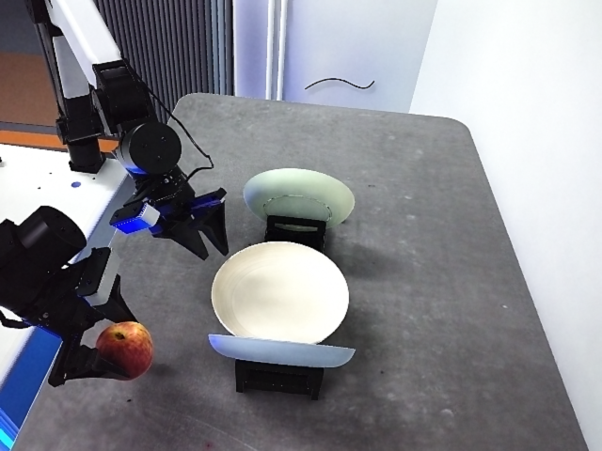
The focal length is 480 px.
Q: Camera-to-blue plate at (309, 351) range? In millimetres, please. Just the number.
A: 559
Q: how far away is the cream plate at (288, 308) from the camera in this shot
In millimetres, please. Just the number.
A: 702
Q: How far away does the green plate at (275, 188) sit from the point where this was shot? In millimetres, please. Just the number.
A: 776
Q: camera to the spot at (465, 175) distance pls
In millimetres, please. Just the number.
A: 1119
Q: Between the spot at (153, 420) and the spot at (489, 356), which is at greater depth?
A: spot at (489, 356)
